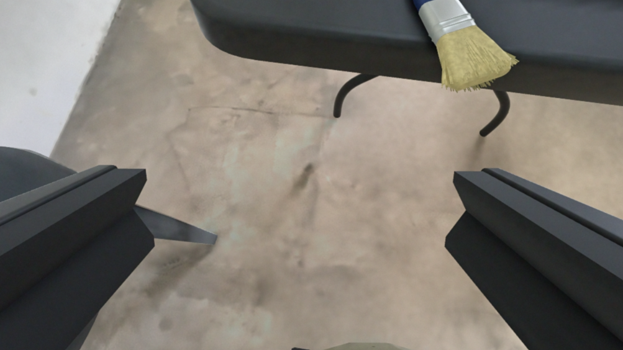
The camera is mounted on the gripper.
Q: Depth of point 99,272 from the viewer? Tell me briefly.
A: 7.2 cm, roughly.
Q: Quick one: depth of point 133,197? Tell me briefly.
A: The depth is 8.6 cm.
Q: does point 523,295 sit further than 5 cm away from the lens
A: Yes.
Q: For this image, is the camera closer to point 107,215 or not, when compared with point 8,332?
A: No.
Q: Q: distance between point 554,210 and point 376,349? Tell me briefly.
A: I'd say 59.8 cm.
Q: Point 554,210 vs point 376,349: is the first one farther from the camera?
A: No.
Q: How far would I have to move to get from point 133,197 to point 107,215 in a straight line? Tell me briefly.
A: That's roughly 1.2 cm.
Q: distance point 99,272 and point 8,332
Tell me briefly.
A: I'd say 2.1 cm.
